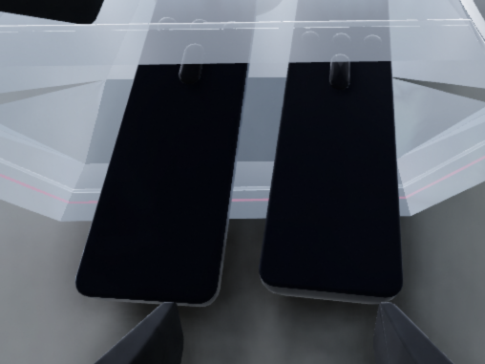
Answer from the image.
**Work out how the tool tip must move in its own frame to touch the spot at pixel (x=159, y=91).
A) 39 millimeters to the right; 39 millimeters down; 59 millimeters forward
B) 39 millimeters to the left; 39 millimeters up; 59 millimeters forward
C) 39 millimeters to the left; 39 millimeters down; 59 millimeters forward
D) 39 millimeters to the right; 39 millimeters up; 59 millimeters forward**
B

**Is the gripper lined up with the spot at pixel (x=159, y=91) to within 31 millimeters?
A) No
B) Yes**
A

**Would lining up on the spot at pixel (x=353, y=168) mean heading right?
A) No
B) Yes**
B

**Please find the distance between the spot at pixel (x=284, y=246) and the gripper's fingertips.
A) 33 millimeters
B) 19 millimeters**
B

